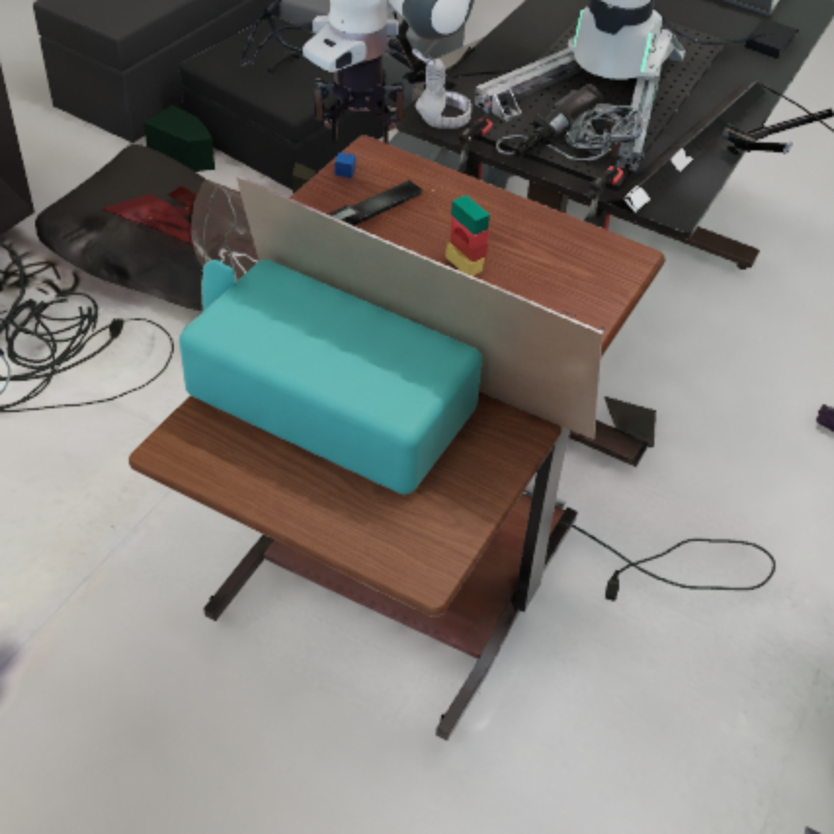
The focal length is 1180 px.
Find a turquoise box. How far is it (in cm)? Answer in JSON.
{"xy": [315, 344], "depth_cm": 174.6}
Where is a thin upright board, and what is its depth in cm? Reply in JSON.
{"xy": [530, 377], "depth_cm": 179.2}
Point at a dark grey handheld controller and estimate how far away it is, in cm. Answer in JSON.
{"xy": [575, 116], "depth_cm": 220.9}
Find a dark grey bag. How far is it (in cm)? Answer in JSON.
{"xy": [153, 188], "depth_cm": 289.3}
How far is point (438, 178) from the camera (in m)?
2.064
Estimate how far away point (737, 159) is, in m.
2.237
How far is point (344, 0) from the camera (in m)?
1.741
